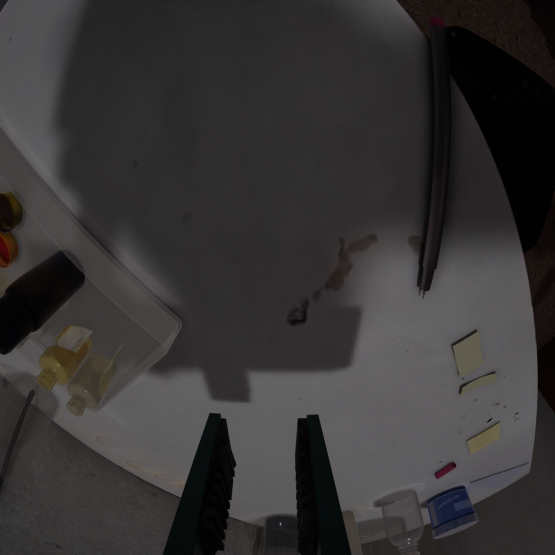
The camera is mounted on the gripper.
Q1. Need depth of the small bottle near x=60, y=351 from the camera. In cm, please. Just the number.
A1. 14.3

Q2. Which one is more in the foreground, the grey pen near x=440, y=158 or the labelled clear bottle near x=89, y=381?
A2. grey pen

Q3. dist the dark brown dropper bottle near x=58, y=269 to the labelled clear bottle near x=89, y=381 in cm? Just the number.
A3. 7.8

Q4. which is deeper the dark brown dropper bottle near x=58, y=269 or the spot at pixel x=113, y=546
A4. spot at pixel x=113, y=546

